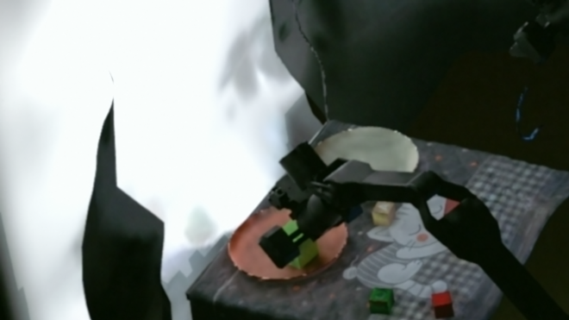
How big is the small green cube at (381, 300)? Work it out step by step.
True size ~ 4.1 cm
Edge pixels: (381, 313), (382, 288)
Apparent size = sqrt((382 - 381)**2 + (313 - 288)**2) = 25 px
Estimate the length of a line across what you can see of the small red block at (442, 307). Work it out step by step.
True size ~ 4.1 cm
Edge pixels: (440, 292), (444, 318)
Apparent size = sqrt((444 - 440)**2 + (318 - 292)**2) = 26 px
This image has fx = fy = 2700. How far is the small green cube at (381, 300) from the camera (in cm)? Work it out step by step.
Depth = focal length * true size / apparent size = 2700 * 4.1 / 25 = 442.8 cm
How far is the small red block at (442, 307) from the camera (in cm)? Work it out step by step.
Depth = focal length * true size / apparent size = 2700 * 4.1 / 26 = 425.8 cm
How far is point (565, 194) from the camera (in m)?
4.473
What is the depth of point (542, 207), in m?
4.452
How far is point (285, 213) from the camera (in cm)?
452.1
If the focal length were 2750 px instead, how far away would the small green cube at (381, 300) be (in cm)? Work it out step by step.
Depth = focal length * true size / apparent size = 2750 * 4.1 / 25 = 451.0 cm
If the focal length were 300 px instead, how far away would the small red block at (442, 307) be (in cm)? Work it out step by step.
Depth = focal length * true size / apparent size = 300 * 4.1 / 26 = 47.3 cm
